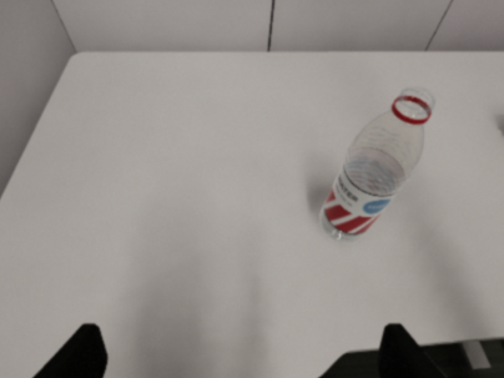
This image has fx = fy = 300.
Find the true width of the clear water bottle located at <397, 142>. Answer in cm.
6 cm.
